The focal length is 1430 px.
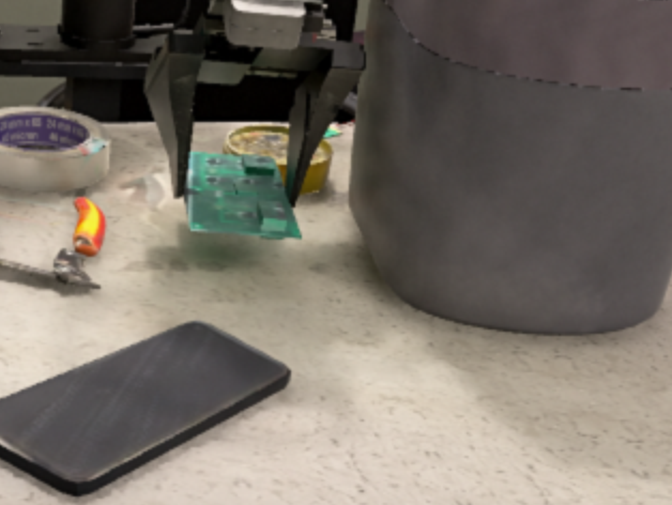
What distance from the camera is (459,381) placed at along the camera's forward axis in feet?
2.700

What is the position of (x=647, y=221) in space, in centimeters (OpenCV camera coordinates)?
(18.6, -1.9, 86.6)

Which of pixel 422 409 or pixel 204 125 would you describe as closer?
pixel 422 409

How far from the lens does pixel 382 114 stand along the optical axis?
3.025ft

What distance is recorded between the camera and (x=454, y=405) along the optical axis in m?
0.798

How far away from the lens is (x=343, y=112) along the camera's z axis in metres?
1.998

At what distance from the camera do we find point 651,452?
2.567ft

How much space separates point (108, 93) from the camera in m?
1.233

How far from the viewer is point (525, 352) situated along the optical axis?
86.7cm

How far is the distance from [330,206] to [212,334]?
0.783 feet

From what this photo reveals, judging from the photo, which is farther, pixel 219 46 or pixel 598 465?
pixel 219 46

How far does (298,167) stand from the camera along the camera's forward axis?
91.1 centimetres

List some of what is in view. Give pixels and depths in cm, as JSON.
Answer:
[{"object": "green circuit board", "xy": [232, 185], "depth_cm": 93.4}, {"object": "black smartphone", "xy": [138, 414], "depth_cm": 72.7}, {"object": "large grey container", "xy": [531, 217], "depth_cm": 84.5}]

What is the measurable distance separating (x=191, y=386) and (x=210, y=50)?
0.233 m

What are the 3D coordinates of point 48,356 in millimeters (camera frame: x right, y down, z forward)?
(-159, 58, 785)

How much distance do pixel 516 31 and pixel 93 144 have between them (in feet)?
1.130

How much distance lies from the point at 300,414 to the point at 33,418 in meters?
0.145

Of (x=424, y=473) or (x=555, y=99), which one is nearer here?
(x=424, y=473)
